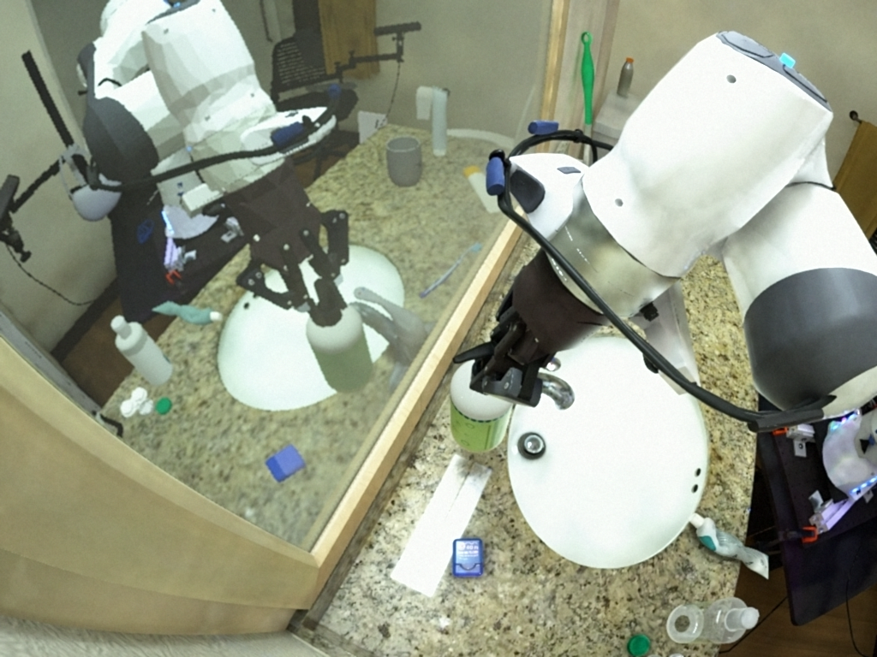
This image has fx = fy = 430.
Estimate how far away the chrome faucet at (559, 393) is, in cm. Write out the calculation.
Real span ≈ 6.7 cm
Opposite edges: (541, 372), (571, 406)
Span in the image = sqrt((571 - 541)^2 + (406 - 372)^2) = 45 px
Depth = focal length * real span / span in the image = 430 * 6.7 / 45 = 64.0 cm
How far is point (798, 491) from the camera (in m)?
0.620
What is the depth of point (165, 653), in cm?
17.0
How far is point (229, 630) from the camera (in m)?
0.273
